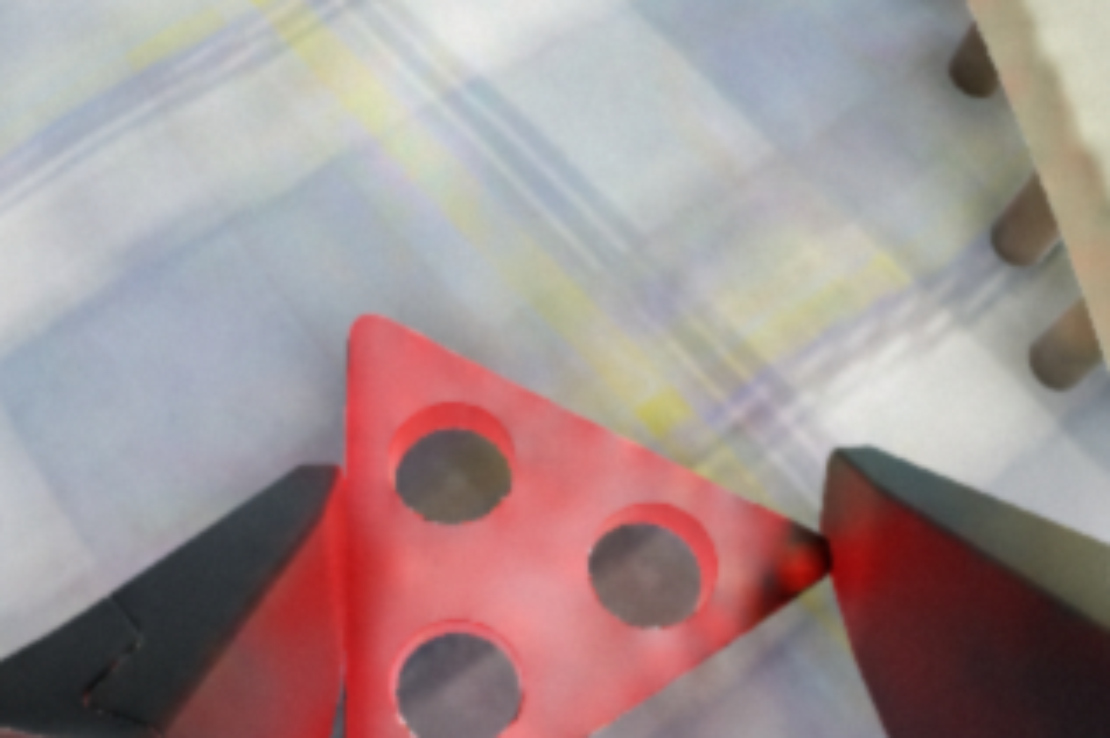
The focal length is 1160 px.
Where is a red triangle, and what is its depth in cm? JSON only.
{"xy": [397, 389], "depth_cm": 11.3}
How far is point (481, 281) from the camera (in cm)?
15.2
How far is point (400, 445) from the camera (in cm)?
11.5
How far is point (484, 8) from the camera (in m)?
0.176
